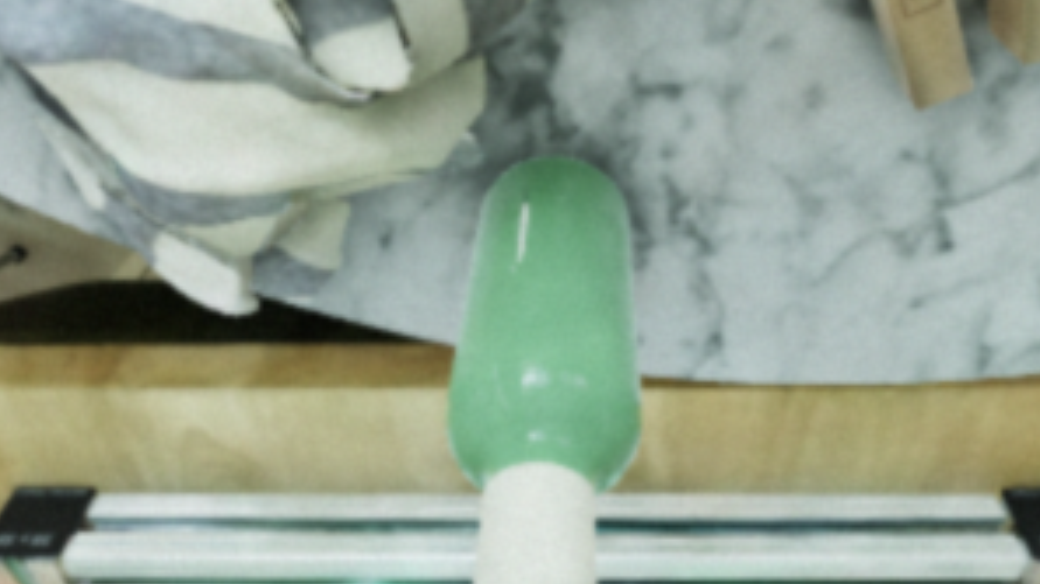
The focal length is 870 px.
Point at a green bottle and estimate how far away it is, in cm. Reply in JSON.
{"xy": [537, 330], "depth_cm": 20.2}
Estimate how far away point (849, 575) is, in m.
0.386
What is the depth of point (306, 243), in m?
0.265
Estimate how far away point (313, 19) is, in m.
0.201
